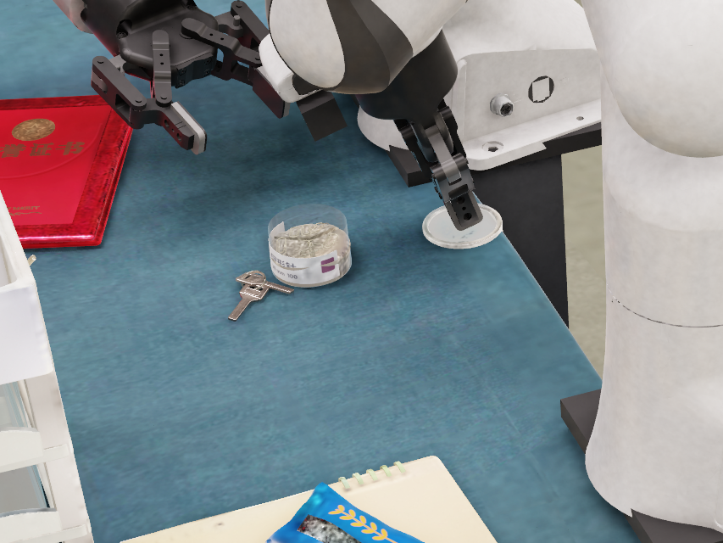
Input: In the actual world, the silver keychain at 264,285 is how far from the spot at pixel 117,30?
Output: Approximately 0.7 feet.
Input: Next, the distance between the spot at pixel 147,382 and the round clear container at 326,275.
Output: About 0.5 feet, straight-line.
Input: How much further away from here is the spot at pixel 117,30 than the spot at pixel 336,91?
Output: The spot at pixel 117,30 is farther by 0.9 feet.
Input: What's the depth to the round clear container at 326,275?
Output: Close to 5.8 feet.
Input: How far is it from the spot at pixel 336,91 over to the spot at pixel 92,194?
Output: approx 1.3 feet
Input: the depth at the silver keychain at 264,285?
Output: Estimated at 5.8 feet.
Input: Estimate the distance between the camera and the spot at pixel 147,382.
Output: It's 5.5 feet away.
